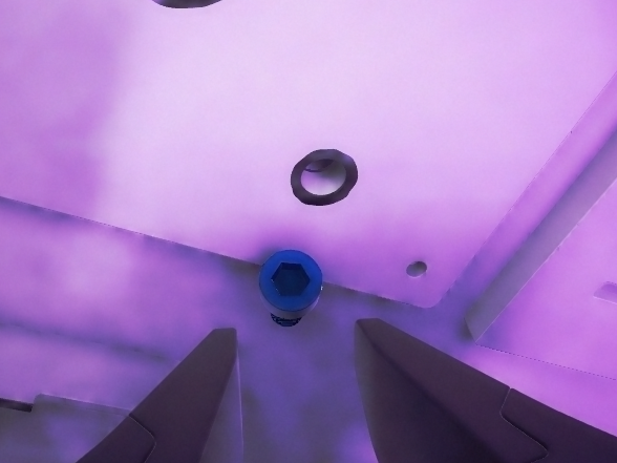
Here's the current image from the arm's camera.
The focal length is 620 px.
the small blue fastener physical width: 13mm
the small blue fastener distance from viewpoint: 123mm
